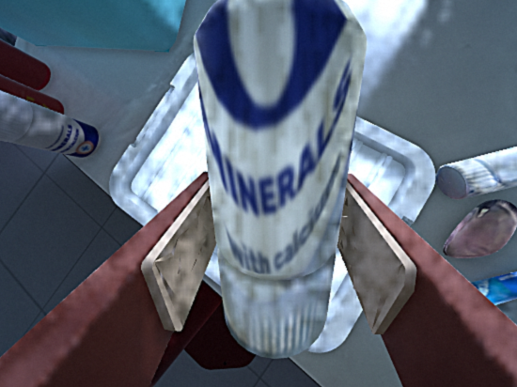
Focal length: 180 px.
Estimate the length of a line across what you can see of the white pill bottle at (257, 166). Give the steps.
True size ≈ 3.5 cm
Edges: (206, 159), (346, 180)
Size in pixels = √((346 - 206)² + (180 - 159)²) = 142 px
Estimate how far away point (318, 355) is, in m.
0.179
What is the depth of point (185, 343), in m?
0.432
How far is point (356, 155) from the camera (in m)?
0.190
